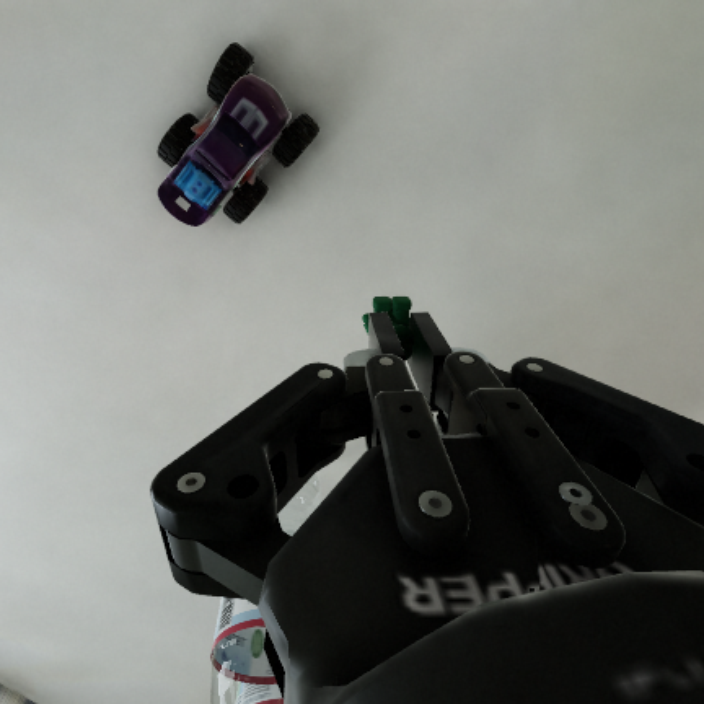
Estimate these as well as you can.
* **remaining TCP advance to the toy car located at (215, 144):** 6.4 centimeters
* **the toy car located at (215, 144) L-R distance from jaws:** left 7.3 centimeters
